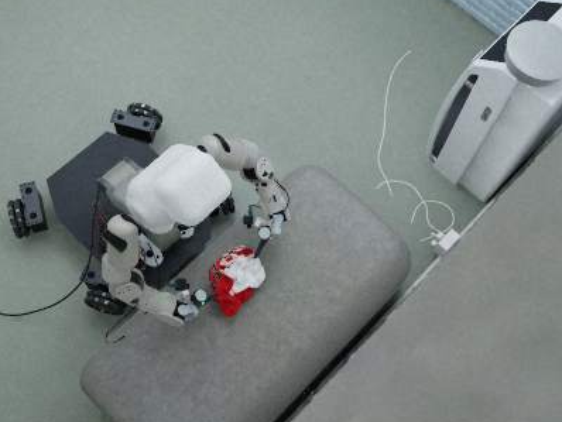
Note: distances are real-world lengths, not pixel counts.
The spot at 485,81 and the spot at 309,57 are 104 cm apart.
Looking through the camera, the spot at 309,57 is about 341 cm away.
The spot at 204,212 appears at a camera distance of 202 cm.
distance from the spot at 129,137 to the spot at 230,150 is roughly 101 cm
In camera coordinates, the spot at 132,370 has a depth of 245 cm.
Of the spot at 485,81 and the spot at 362,143, the more distant from the viewpoint is the spot at 362,143.
Of the spot at 230,150 and the spot at 129,137, the one nearer the lens is the spot at 230,150.
